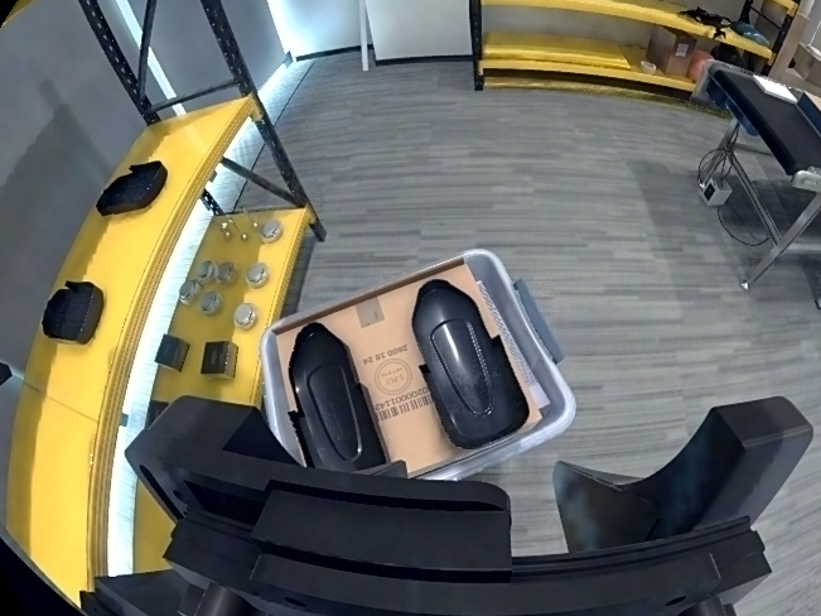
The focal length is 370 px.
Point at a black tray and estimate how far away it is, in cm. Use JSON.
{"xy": [492, 404], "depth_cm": 60.0}
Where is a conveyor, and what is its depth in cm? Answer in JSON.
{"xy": [783, 140], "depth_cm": 80.9}
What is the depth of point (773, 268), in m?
1.391
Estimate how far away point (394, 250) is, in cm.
148.3
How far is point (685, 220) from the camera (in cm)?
152.5
